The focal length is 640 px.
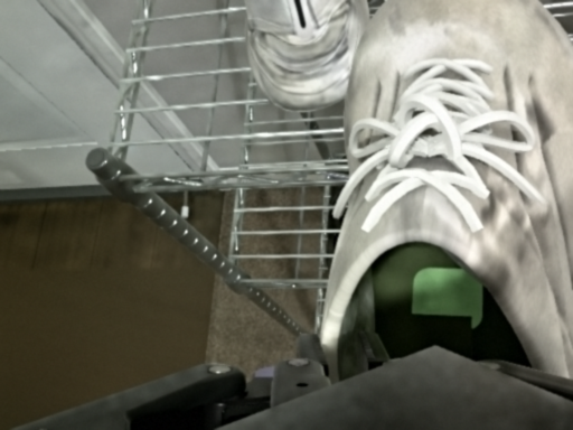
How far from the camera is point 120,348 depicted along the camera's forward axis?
1.418 meters

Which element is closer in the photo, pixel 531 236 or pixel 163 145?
pixel 531 236

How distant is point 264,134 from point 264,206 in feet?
3.195

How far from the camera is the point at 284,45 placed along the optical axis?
1.404ft

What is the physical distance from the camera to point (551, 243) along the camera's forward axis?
0.196m

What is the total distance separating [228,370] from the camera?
0.480ft

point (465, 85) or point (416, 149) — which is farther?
point (465, 85)

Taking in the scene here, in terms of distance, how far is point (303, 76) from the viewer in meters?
0.441

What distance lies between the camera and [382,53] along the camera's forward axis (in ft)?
0.935

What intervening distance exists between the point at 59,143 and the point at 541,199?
4.309 ft

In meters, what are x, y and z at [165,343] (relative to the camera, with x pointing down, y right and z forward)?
(0.277, -0.262, 1.394)

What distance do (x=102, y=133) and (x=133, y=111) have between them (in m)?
0.834

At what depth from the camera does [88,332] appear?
4.770ft

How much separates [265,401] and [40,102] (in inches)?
47.37

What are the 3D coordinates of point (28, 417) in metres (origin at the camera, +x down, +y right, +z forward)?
(0.443, -0.566, 1.415)

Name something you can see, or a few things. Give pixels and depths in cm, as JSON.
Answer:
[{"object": "wire rack", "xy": [153, 206], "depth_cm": 56.0}]

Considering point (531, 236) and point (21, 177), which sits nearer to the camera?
point (531, 236)

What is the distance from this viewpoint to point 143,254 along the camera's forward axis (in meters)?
1.491
